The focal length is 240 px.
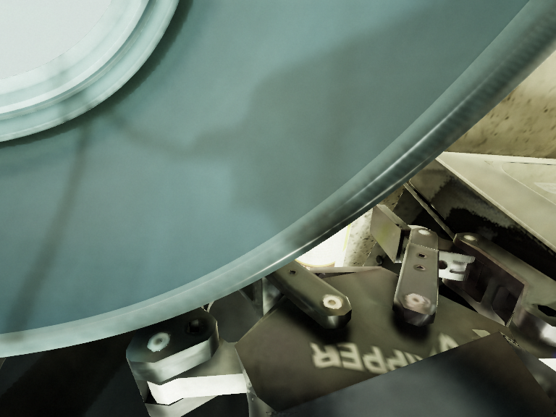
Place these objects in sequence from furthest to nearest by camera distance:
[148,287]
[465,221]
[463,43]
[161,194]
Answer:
[465,221] > [161,194] > [148,287] > [463,43]

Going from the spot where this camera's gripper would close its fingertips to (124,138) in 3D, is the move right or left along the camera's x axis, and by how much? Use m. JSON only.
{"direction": "left", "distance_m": 0.093}

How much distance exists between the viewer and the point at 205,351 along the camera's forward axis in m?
0.07

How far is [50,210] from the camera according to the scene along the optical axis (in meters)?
0.09

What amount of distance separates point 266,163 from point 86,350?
0.15 m

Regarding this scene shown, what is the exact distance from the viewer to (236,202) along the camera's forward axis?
0.222 feet

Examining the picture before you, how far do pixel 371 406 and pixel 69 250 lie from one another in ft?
0.33

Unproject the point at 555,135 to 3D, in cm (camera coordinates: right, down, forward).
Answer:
(22.1, -5.9, 19.1)

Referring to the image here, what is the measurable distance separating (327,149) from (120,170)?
0.09m

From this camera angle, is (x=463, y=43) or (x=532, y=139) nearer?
(x=463, y=43)

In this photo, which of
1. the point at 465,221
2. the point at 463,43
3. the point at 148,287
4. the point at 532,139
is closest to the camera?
the point at 463,43

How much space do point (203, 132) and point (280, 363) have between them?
0.269ft

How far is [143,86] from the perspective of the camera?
10.8cm

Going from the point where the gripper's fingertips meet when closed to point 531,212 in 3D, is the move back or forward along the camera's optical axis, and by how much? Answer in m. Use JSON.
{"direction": "back", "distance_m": 0.065}

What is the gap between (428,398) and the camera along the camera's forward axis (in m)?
0.04

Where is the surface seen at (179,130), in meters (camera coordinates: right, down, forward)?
(-0.041, -0.032, 0.098)

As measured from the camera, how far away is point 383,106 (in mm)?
46

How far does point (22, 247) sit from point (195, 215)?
6.7 centimetres

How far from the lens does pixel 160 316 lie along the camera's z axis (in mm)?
62

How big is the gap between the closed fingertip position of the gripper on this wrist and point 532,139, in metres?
0.19

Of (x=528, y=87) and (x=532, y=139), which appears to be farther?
(x=532, y=139)

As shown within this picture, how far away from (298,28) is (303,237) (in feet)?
0.22

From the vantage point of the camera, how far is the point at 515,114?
0.577ft

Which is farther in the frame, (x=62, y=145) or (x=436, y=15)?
(x=62, y=145)

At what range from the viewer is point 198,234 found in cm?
6.9

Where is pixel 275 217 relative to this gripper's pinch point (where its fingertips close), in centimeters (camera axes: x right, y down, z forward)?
(-2.6, -0.2, -11.5)

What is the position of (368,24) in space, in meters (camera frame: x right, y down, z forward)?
(0.021, -0.042, 0.055)
